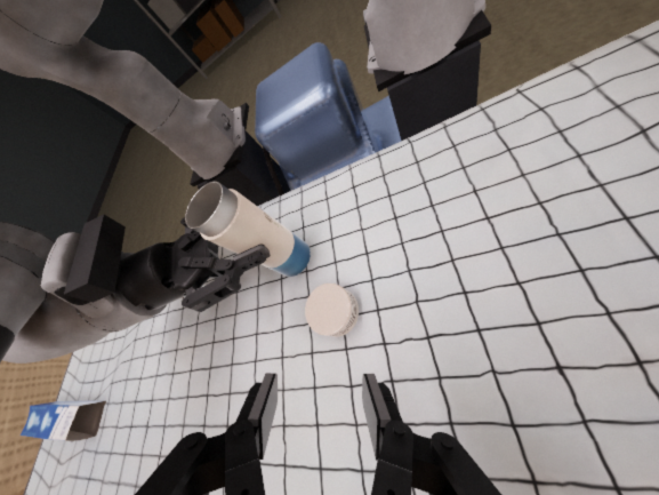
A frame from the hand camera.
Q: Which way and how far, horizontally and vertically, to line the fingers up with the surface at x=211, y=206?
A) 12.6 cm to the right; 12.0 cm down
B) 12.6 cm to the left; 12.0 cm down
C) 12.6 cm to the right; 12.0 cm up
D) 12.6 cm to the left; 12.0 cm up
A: D
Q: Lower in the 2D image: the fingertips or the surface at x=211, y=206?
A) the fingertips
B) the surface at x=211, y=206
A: A
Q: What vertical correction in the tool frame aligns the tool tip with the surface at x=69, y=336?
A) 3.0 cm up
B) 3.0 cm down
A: B
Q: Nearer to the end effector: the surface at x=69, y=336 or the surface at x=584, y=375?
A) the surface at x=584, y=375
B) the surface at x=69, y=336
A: A
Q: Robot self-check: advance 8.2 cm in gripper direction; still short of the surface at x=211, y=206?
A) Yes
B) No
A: A
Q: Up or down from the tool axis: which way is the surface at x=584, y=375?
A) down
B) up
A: A
